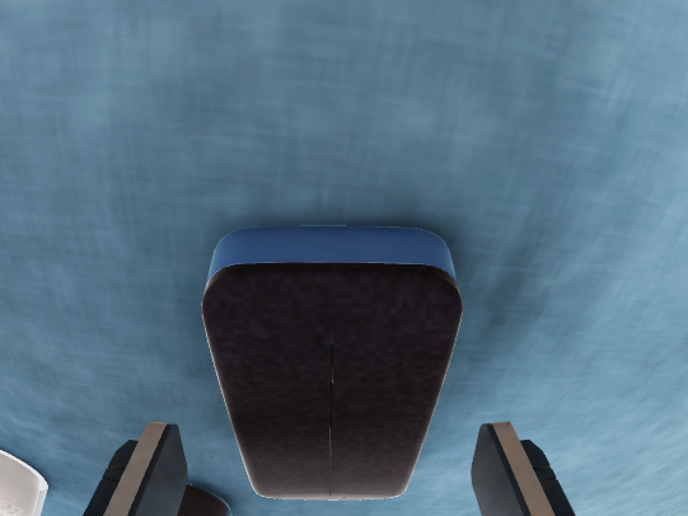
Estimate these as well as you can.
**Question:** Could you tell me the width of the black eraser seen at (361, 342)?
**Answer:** 2.1 inches

